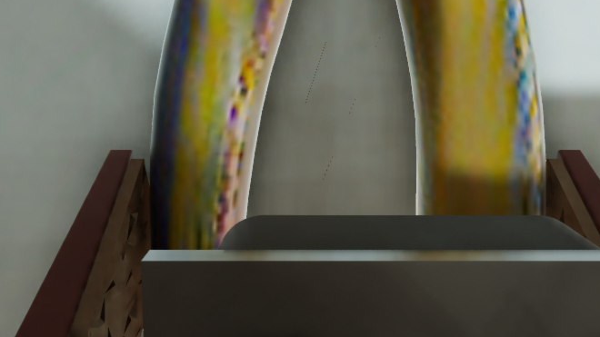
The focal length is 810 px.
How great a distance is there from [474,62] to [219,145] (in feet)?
0.129

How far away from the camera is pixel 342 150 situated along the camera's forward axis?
15.6 cm

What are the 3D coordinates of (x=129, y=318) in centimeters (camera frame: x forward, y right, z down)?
(11.4, -2.4, 2.1)

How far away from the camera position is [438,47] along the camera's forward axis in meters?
0.120

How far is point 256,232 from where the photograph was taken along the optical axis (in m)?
0.048

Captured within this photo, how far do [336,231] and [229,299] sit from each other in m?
0.014

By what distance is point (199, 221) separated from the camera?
0.395 feet

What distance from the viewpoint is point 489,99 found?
4.68 inches

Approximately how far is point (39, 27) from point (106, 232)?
6.1cm

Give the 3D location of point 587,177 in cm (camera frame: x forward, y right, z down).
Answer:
(12.0, 4.3, 0.1)

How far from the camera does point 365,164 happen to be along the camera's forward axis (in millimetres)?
156

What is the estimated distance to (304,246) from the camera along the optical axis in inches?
1.76

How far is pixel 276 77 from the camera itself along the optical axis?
0.506 ft

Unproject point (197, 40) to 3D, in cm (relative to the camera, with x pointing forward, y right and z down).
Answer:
(11.7, -1.5, -1.9)

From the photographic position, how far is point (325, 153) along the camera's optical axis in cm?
15.6
